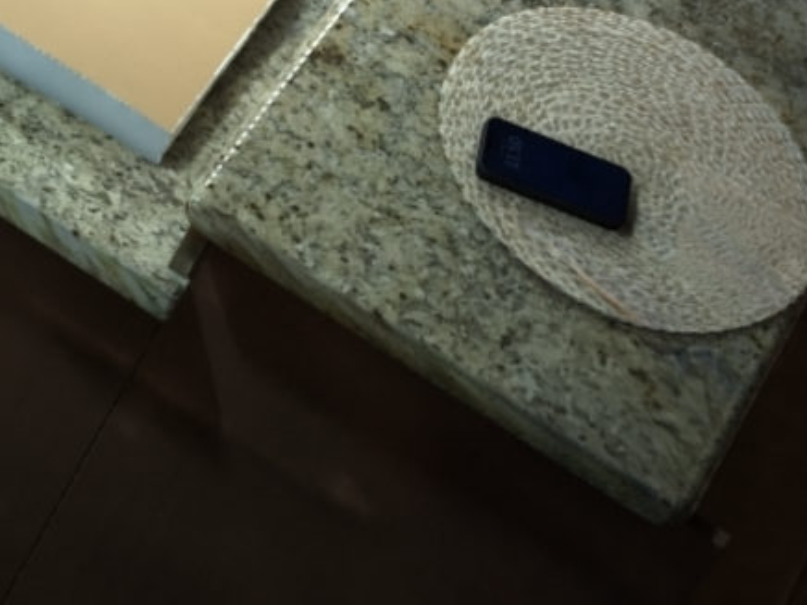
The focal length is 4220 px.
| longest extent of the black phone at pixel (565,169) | 0.15 m |
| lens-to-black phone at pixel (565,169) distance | 3.76 m |
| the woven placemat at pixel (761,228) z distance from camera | 3.83 m |
